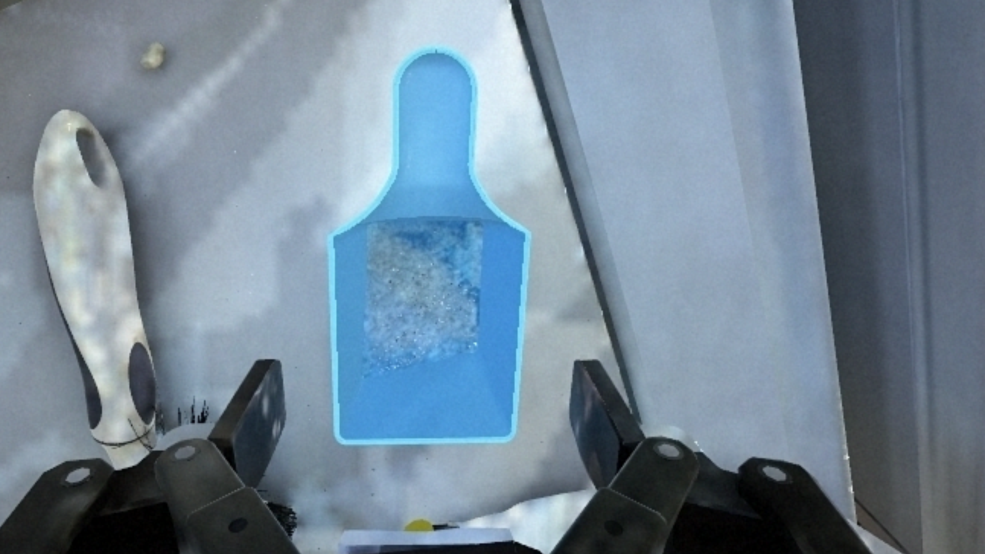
Taken left-right from the claw, the spot at pixel (982, 117) is located 21 centimetres to the right.
From the end effector fingertips to the blue plastic scoop @ (443, 362) it is 4 centimetres.
From the viewpoint of this photo, the spot at pixel (982, 117) is 20 centimetres away.
